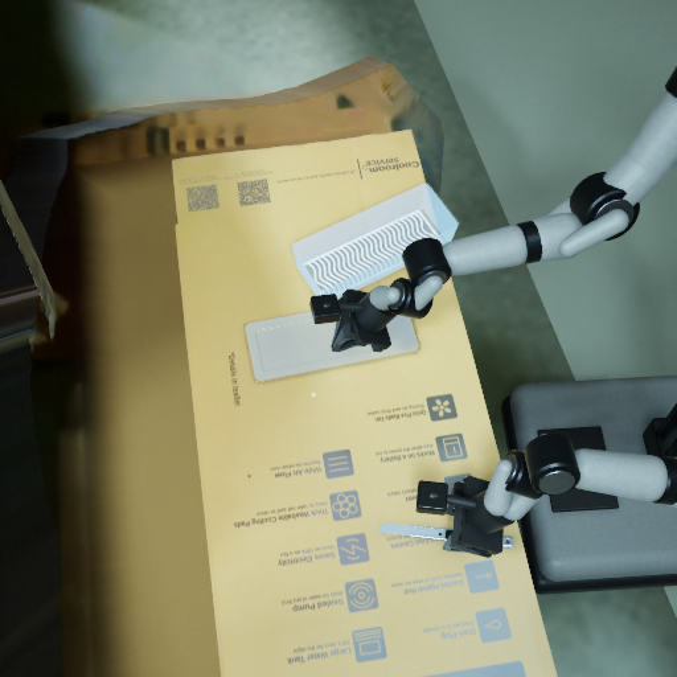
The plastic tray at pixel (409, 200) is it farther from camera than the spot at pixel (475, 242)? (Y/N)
Y.
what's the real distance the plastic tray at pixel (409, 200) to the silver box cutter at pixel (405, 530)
About 61 cm.
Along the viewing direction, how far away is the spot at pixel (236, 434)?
The spot at pixel (236, 434) sits about 153 cm away.
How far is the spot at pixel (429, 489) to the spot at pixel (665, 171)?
58 cm or so.
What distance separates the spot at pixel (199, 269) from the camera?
Approximately 169 cm.
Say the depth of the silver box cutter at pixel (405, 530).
About 145 cm.
